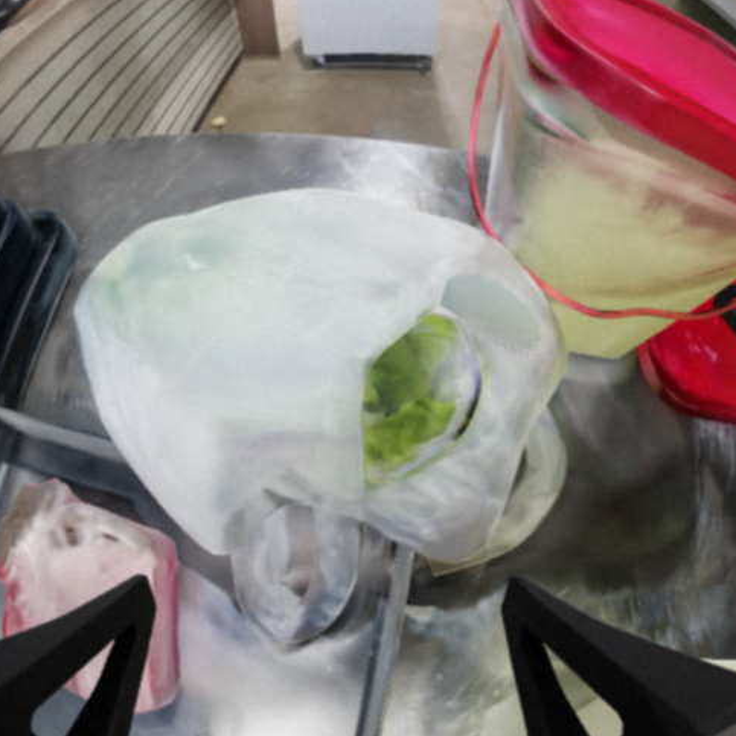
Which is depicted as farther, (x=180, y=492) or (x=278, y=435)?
(x=180, y=492)

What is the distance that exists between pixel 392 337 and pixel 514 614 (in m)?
0.103

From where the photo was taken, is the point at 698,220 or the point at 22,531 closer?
the point at 698,220

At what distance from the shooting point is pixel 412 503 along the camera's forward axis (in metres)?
0.210

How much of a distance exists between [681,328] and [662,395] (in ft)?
0.241

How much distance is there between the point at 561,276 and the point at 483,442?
0.329 feet

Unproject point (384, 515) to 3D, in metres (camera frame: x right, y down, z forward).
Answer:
(0.009, 0.070, 0.209)

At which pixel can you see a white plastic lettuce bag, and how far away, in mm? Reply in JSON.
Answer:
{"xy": [300, 314], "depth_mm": 180}

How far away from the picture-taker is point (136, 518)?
262 millimetres

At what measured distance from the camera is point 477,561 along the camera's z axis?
0.811 ft

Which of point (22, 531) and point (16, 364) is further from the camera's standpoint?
point (16, 364)

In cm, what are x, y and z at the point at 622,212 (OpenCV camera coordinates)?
(11.4, -6.9, 17.3)

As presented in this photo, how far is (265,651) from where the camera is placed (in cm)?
23.1

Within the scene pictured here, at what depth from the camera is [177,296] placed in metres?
0.203

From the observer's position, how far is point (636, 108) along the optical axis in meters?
0.116

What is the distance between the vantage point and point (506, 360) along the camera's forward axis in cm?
23.5

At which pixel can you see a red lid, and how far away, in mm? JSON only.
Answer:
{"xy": [553, 9], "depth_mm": 129}

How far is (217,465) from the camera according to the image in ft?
0.688

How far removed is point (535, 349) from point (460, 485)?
0.267 ft
